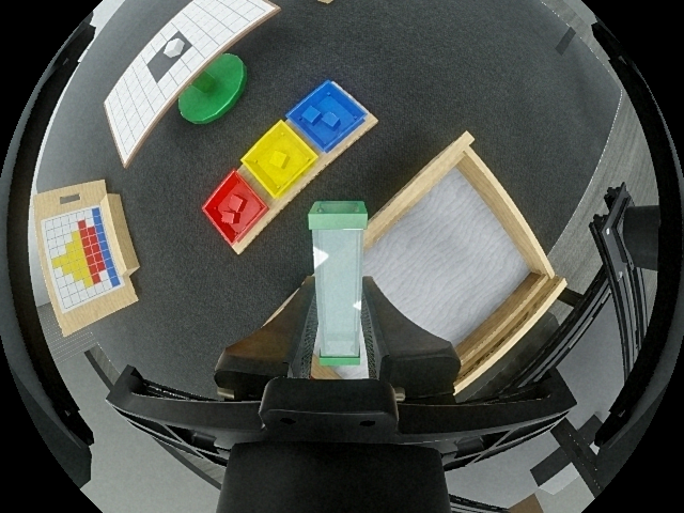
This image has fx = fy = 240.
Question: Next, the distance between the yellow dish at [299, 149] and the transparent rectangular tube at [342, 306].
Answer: Approximately 7.1 in.

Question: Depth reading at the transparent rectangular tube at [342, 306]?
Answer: Approximately 4.4 in.

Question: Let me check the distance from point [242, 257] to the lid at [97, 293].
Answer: Approximately 9.8 in.

